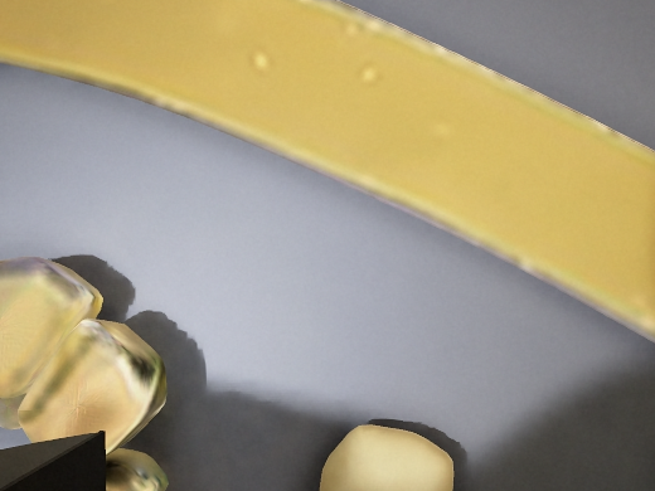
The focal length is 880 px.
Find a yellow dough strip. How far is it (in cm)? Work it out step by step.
Location: (150, 33)
Opposite edges: (388, 205), (456, 53)
Size in pixels = √((456 − 388)² + (205 − 53)²) = 167 px
Actual size ≈ 2.9 cm
Depth = focal length × actual size ÷ size in pixels = 880 × 2.9 ÷ 167 = 15.3 cm
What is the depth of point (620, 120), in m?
0.152
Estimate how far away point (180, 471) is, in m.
0.144
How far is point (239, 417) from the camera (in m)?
0.145
